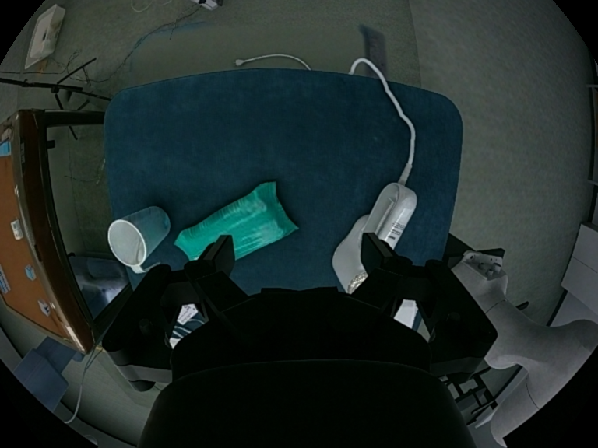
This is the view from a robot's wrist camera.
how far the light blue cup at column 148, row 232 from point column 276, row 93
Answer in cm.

Approximately 28.6 centimetres.

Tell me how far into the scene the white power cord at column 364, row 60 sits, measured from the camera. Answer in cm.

Approximately 30.2 centimetres.

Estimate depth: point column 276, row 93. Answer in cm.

Approximately 31.9 centimetres.

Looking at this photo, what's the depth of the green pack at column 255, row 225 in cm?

Approximately 34.8 centimetres.

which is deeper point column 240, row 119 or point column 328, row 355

Point column 240, row 119.

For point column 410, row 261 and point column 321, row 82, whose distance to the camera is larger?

Point column 321, row 82.

